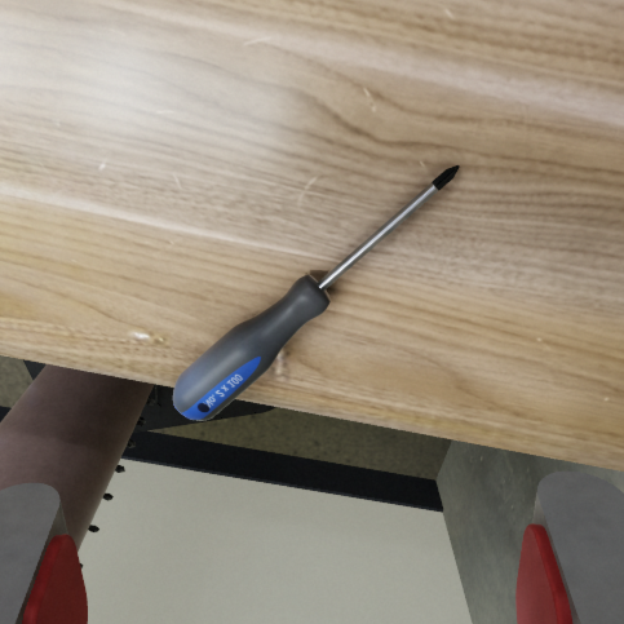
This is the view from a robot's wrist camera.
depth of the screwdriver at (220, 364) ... 0.326 meters
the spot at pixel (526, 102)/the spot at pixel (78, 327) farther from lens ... the spot at pixel (78, 327)
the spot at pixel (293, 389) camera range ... 0.371 meters
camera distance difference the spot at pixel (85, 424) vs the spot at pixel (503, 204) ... 0.402 meters
